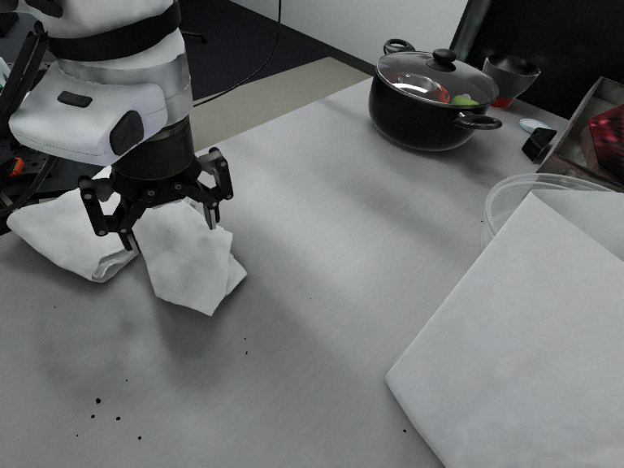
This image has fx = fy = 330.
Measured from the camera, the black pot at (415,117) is 625 millimeters away.
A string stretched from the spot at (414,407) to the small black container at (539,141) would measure 638 millimeters.
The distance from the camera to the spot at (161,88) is 239 millimeters.
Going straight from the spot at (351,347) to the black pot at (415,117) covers 446 millimeters.
